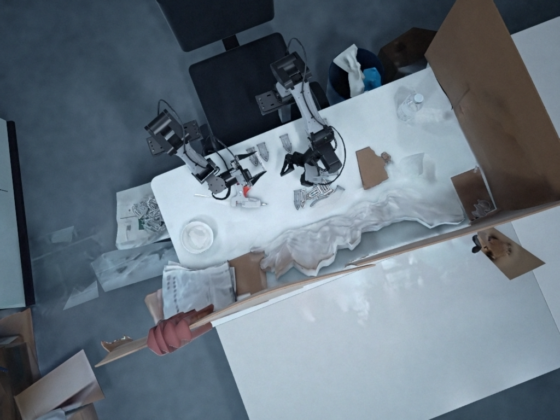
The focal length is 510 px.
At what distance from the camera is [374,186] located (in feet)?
6.406

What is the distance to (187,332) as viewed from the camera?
4.355ft

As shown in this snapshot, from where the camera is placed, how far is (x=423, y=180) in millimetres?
1964

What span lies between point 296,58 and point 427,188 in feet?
2.430

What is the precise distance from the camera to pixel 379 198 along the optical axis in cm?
195.0

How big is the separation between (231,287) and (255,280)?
3.64 inches

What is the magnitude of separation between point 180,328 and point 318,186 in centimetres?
83.9

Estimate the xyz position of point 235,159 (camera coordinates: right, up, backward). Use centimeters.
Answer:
(-15.1, 17.3, -174.3)

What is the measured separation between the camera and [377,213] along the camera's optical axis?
189.1 centimetres

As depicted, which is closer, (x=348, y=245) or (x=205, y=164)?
(x=205, y=164)

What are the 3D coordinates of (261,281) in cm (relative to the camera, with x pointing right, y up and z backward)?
(-6.9, -27.3, -193.0)

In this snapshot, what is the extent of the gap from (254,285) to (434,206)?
74.8cm

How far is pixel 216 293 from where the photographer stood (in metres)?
1.915

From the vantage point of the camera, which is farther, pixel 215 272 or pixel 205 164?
pixel 215 272

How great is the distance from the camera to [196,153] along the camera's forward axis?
5.561ft

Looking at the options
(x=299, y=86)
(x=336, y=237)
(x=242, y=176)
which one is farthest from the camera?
(x=336, y=237)

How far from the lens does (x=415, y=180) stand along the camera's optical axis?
77.32 inches
